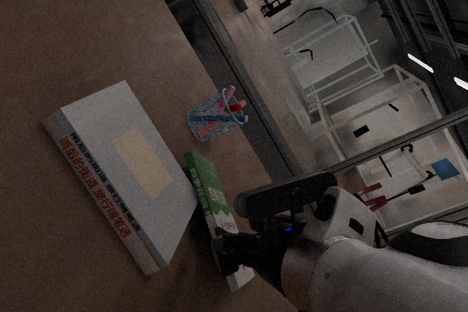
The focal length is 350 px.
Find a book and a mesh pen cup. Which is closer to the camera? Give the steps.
Book: at (156, 206), depth ≈ 48.4 cm
Mesh pen cup: at (196, 129), depth ≈ 78.1 cm
Depths: 48.4 < 78.1
Closer: book
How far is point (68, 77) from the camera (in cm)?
50.3
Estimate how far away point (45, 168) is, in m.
0.396
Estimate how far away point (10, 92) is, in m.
0.402
